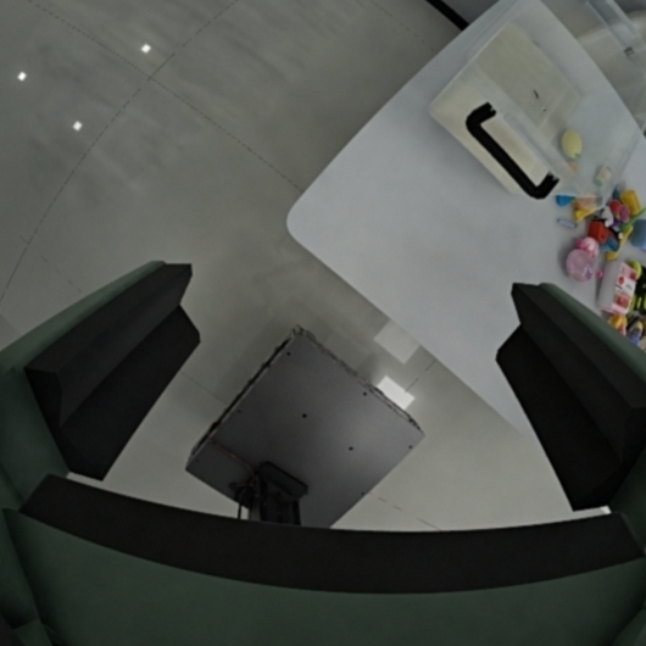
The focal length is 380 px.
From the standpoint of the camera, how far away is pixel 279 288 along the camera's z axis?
135.9 cm

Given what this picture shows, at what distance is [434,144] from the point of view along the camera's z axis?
0.595 meters

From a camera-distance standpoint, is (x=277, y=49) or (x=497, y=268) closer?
(x=497, y=268)

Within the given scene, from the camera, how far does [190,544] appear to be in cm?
2.2

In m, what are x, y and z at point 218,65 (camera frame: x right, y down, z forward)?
(-0.399, -0.957, 1.144)

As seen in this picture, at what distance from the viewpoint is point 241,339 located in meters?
1.386

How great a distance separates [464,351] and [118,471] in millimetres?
1557

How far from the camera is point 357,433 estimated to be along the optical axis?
1110 millimetres

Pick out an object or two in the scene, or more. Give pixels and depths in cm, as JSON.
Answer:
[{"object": "clear plastic bin", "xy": [566, 56], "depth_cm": 52.2}, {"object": "pink white boxy toy", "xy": [618, 276], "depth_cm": 63.5}]

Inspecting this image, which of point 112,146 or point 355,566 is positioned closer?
point 355,566

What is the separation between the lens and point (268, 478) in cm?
109.8

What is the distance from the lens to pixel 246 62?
45.42 inches

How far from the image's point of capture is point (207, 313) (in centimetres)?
135.1

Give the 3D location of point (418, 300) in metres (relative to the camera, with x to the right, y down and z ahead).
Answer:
(0.170, -0.041, 0.655)

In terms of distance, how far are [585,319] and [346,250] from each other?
575mm

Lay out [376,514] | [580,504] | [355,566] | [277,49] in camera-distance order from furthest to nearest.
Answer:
1. [376,514]
2. [277,49]
3. [580,504]
4. [355,566]

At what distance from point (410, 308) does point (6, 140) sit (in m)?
1.733

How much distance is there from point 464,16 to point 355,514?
7.414ft
